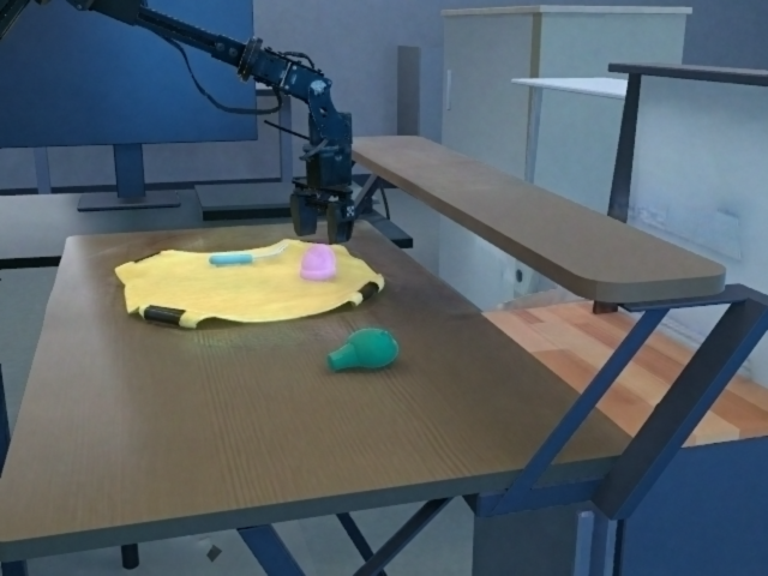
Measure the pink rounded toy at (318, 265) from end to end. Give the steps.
Physical span: about 4.2 cm
Edge pixels: (318, 244), (318, 280)
Span in pixels = 280 - 244 = 36 px
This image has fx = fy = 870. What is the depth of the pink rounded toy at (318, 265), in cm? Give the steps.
Distance = focal length * physical span / span in pixels = 870 * 4.2 / 36 = 101.5 cm
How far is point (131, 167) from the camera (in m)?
1.898
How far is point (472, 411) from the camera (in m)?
0.683
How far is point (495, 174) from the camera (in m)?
0.991
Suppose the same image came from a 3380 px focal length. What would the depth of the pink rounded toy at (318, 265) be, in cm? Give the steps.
Distance = focal length * physical span / span in pixels = 3380 * 4.2 / 36 = 394.3 cm
